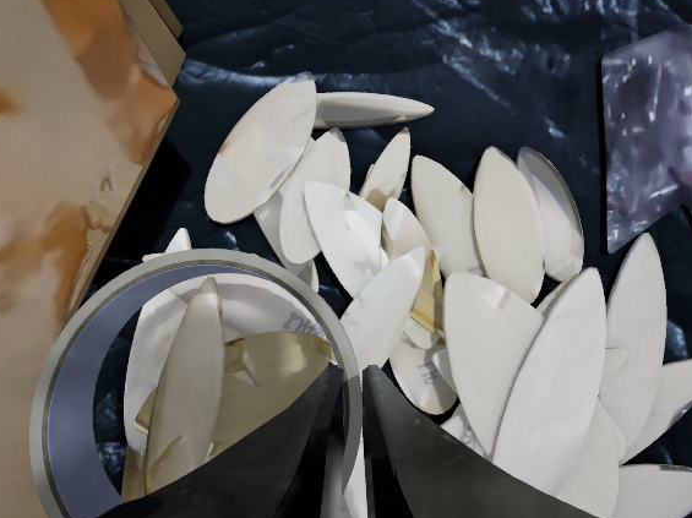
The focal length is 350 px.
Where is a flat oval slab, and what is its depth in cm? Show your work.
Location: (184, 365)
Edges: (159, 381), (221, 395)
Apparent size = √((221 − 159)² + (395 − 381)²) = 64 px
True size ≈ 2.6 cm
Distance = focal length × true size / apparent size = 350 × 2.6 / 64 = 14.2 cm
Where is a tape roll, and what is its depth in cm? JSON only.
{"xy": [60, 439], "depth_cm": 10.0}
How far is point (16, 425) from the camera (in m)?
0.130
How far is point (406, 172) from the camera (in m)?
0.182
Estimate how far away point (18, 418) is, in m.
0.130
